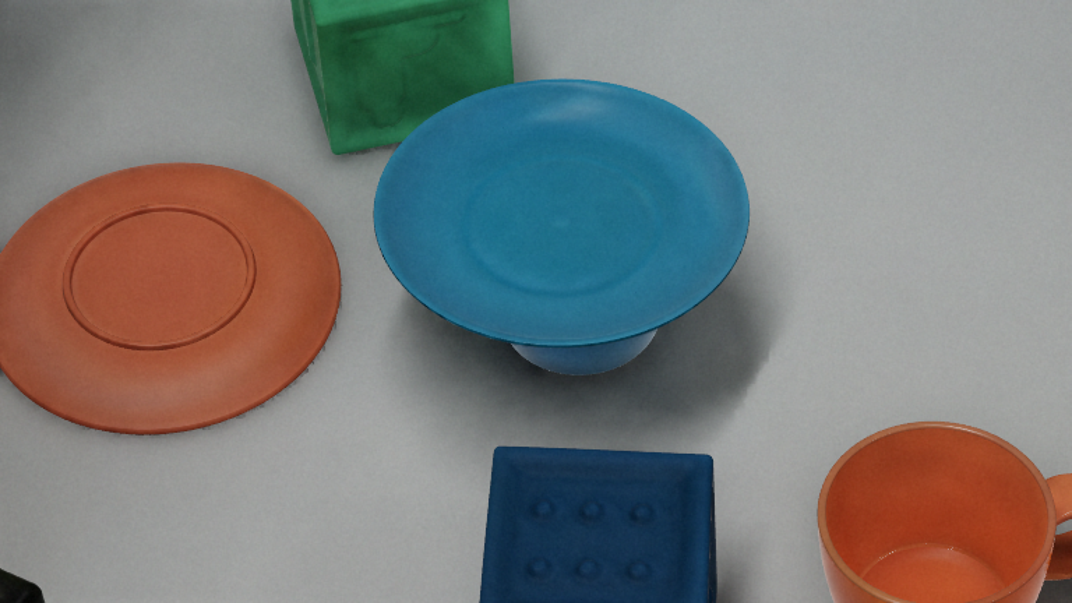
The real-world width of the blue dish @ <510, 240> is close to 9.8 centimetres.
Along the camera's viewing axis, the orange plate @ <225, 253> is 107.7 centimetres out.
The estimated distance from the orange plate @ <225, 253> to the blue dish @ <510, 240> is 9.4 centimetres.
